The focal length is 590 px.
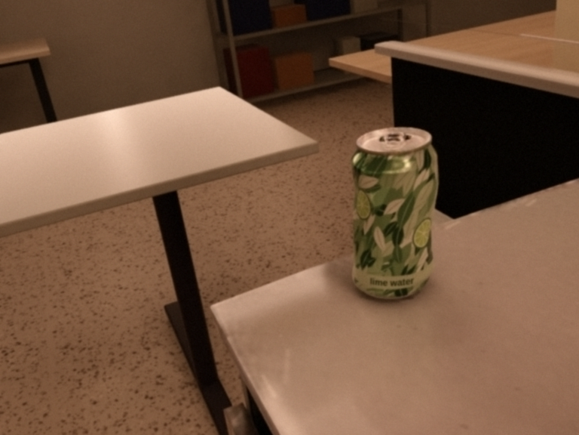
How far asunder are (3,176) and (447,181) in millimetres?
1014

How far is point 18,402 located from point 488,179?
1448 millimetres

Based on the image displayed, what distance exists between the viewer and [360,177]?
416mm

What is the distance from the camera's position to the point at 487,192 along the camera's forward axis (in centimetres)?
129.4

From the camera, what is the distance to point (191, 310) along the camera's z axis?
58.98 inches

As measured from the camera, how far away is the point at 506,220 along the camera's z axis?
545mm

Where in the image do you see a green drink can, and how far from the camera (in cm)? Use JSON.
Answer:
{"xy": [399, 169], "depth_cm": 39.7}

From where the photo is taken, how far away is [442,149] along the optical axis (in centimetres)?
140.7

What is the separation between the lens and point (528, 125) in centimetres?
112.3

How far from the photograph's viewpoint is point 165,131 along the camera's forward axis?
4.708ft

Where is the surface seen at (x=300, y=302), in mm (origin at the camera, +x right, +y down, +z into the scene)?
(9, 67, 466)

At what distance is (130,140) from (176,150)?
0.182 meters

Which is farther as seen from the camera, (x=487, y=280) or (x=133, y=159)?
(x=133, y=159)

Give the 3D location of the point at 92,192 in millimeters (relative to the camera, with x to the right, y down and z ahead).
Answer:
(-375, -48, 1115)

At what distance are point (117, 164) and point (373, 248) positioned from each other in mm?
932

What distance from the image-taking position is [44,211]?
1059mm

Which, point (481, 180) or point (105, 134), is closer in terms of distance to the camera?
point (481, 180)

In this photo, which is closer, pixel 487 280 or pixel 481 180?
pixel 487 280
